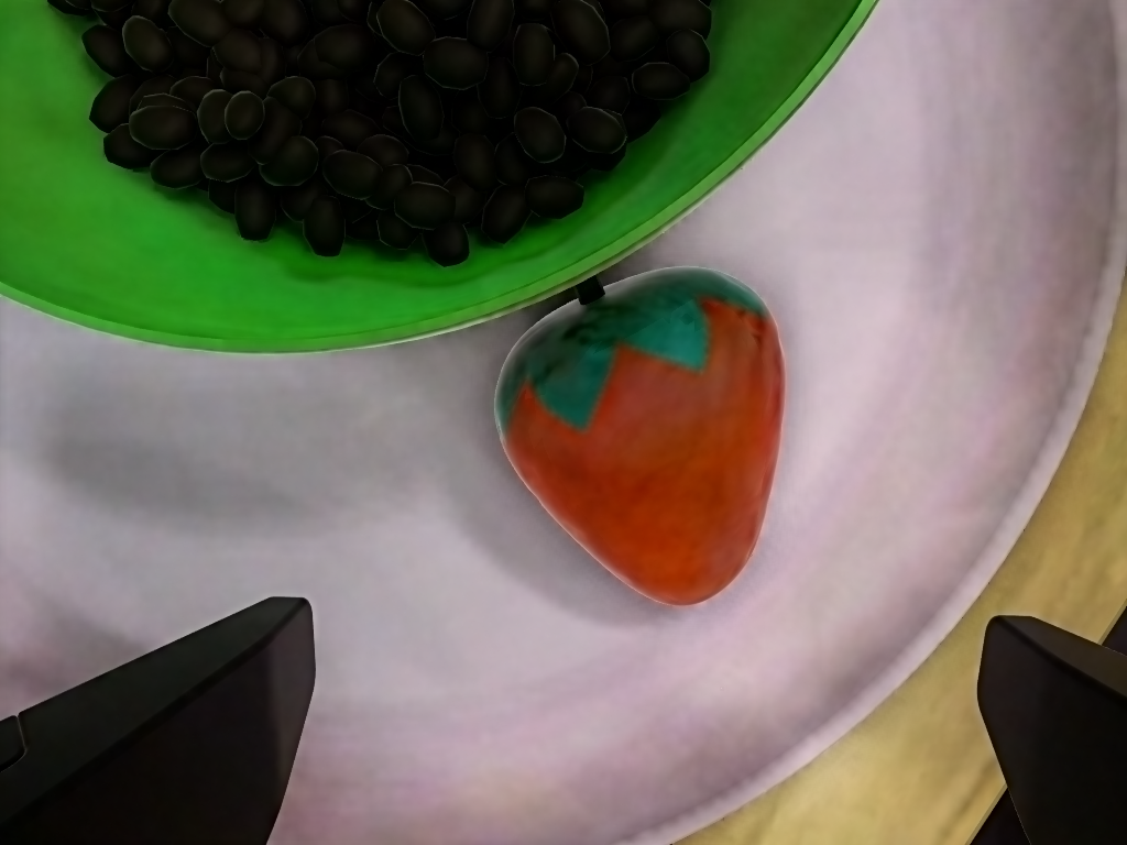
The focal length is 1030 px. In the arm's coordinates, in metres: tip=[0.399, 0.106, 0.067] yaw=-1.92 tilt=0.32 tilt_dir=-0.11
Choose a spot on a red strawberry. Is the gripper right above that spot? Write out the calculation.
Red strawberry: pixel (633, 399)
Spot straight below the gripper: (650, 591)
Offset right in the image: about -0.003 m
Offset up in the image: about 0.028 m
Image right, in the arm's axes = (cos(yaw), sin(yaw)) = (cos(-1.92), sin(-1.92)) = (-0.342, -0.940)
Image up, in the arm's axes = (-sin(yaw), cos(yaw)) = (0.940, -0.342)
Move = offset right * image right + offset up * image up = -0.003 * (-0.342, -0.940) + 0.028 * (0.940, -0.342) = (0.027, -0.007) m
Target = tip + move = (0.399, 0.106) + (0.027, -0.007) = (0.426, 0.099) m
Length of the move = sqrt(0.027^2 + (-0.007)^2) = 0.028 m
Lined up (within 0.02 m)? 0.028 >= 0.02, so no
